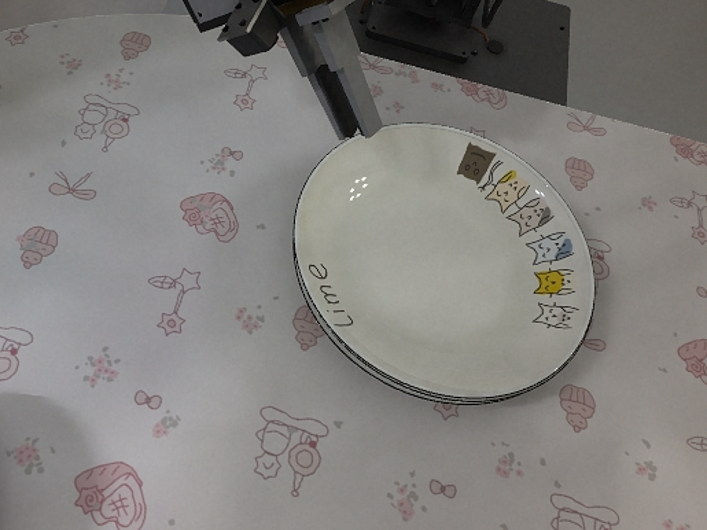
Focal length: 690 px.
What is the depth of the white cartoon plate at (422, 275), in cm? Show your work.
Actual size: about 20.3 cm
Opposite edges: (333, 149), (555, 372)
Size in pixels = sqrt((555 - 333)^2 + (372 - 149)^2) = 315 px
Distance = focal length * actual size / size in pixels = 690 * 20.3 / 315 = 44.5 cm
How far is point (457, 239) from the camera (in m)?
0.49
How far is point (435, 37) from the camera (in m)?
1.10
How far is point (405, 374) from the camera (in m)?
0.41
